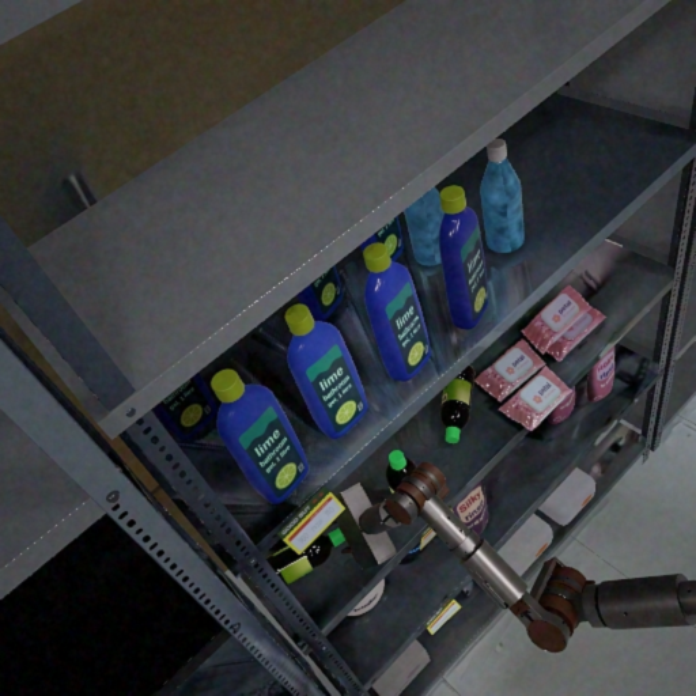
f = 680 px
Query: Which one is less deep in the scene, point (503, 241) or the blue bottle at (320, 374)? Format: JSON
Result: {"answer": "blue bottle at (320, 374)"}
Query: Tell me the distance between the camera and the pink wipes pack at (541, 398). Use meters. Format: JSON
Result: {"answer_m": 1.497}
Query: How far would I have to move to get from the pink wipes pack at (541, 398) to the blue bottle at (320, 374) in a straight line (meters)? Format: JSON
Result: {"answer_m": 0.687}
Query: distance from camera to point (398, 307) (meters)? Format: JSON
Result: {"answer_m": 1.043}
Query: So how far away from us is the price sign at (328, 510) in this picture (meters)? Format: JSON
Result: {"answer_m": 1.083}
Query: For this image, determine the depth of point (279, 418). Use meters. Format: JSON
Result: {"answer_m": 0.974}
